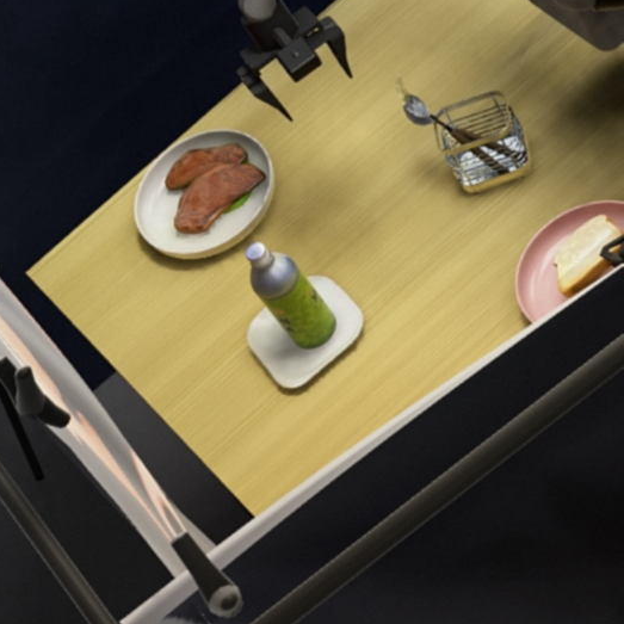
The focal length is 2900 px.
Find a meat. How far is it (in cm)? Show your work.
Position in the image: (184, 166)
Edge pixels: (165, 178), (240, 146)
Span in pixels = sqrt((240 - 165)**2 + (178 - 146)**2) = 82 px
Real span ~ 11.4 cm
Depth = focal length * real span / span in pixels = 2900 * 11.4 / 82 = 403.2 cm
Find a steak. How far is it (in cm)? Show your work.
Position in the image: (235, 178)
Edge pixels: (175, 227), (247, 163)
Span in pixels = sqrt((247 - 175)**2 + (227 - 163)**2) = 96 px
Real span ~ 13.2 cm
Depth = focal length * real span / span in pixels = 2900 * 13.2 / 96 = 398.8 cm
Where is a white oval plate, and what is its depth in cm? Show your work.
Position in the image: (152, 201)
Edge pixels: (152, 246), (257, 142)
Span in pixels = sqrt((257 - 152)**2 + (246 - 142)**2) = 148 px
Real span ~ 20.1 cm
Depth = focal length * real span / span in pixels = 2900 * 20.1 / 148 = 393.9 cm
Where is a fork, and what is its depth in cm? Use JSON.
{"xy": [422, 111], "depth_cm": 371.1}
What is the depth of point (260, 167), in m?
3.94
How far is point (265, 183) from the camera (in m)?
3.92
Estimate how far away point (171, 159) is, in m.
3.99
